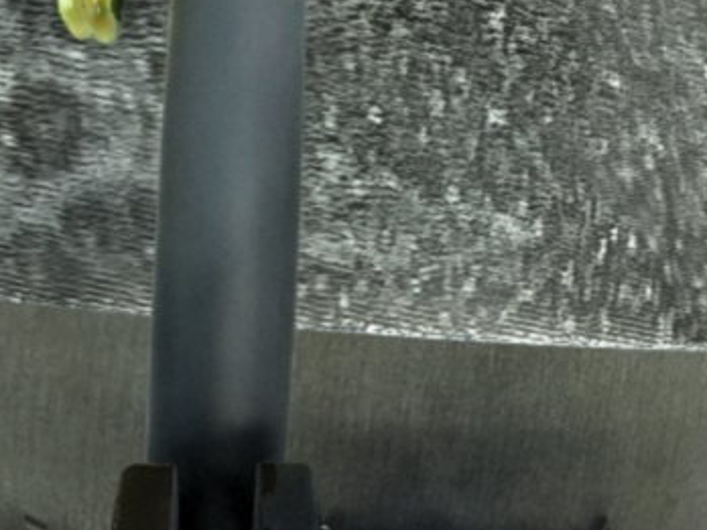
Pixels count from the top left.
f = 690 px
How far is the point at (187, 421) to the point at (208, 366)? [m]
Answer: 0.009 metres.
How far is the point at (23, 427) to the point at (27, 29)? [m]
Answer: 0.964 metres.
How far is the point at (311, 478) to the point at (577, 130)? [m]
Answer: 0.151 metres.
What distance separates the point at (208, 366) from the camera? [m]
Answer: 0.093 metres.
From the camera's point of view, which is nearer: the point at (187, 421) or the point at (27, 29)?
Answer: The point at (187, 421).
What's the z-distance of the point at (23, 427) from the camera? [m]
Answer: 0.969 metres.
